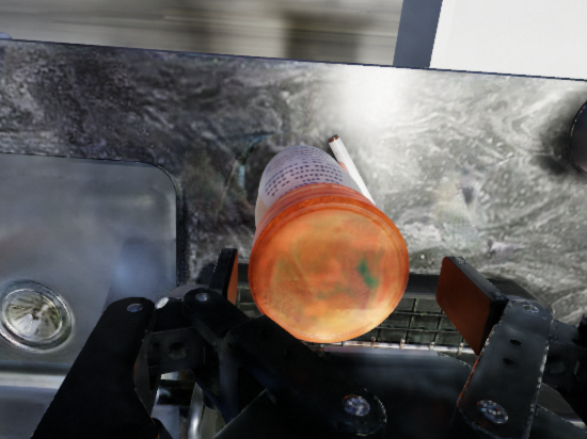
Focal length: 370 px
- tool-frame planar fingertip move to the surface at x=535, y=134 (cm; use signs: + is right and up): (19, 4)
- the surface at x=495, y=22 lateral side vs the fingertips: right
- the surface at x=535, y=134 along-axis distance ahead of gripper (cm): 16
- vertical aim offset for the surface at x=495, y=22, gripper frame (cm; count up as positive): 15
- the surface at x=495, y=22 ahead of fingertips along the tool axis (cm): 35
